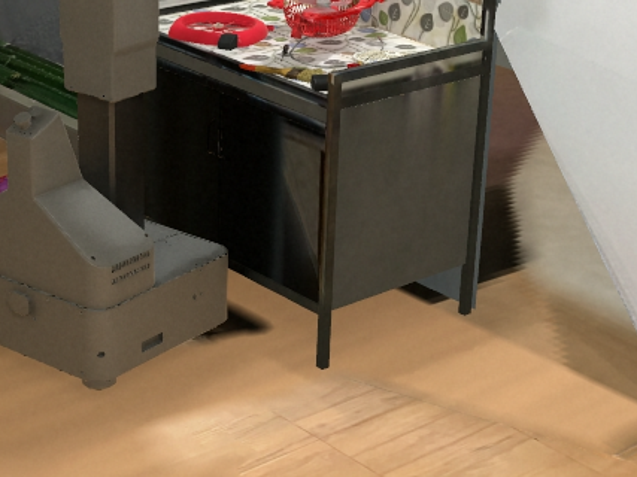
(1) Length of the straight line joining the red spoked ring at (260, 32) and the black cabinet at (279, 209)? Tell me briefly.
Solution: Best guess: 0.50 m.
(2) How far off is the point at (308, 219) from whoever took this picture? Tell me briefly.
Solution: 3.90 m.
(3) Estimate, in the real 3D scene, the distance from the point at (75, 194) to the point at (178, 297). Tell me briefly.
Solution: Best guess: 0.36 m.
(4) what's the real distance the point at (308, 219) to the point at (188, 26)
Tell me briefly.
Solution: About 0.68 m, straight-line.
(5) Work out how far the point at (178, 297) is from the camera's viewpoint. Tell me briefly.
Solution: 3.92 m or so.
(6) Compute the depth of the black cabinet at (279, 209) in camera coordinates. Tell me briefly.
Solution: Somewhere near 3.98 m.
